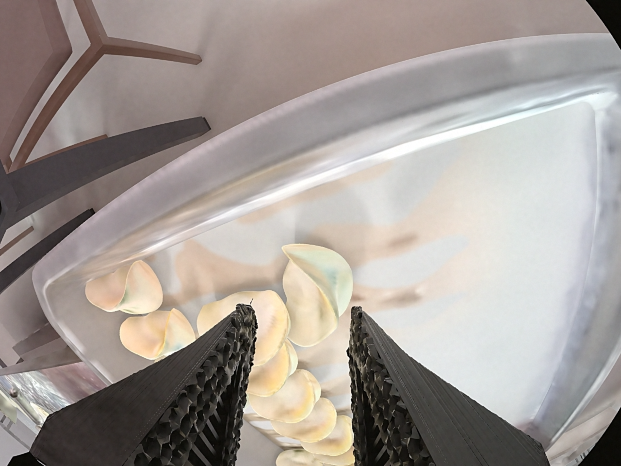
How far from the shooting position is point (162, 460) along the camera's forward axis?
0.101ft

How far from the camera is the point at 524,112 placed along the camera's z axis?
0.082 metres

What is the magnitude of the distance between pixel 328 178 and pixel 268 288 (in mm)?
66

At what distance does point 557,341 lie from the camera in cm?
15.7

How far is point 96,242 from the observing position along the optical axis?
0.084m

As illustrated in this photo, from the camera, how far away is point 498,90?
57 millimetres

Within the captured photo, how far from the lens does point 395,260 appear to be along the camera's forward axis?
0.425 ft

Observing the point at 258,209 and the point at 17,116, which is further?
the point at 17,116

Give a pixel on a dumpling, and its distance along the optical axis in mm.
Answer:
(314, 288), 117 mm

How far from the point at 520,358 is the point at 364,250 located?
0.171 m

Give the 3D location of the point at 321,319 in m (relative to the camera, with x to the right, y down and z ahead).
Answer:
(0.005, 0.037, 0.116)

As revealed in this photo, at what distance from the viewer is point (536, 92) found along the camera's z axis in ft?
0.204

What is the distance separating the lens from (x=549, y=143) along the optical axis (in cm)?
9.7

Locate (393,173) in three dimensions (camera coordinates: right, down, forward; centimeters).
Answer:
(3.4, -2.4, 11.1)

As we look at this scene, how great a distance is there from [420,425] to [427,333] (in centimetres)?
12.9

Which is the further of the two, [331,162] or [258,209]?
[258,209]

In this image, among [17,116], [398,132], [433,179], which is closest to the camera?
[398,132]

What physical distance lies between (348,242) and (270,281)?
44 mm
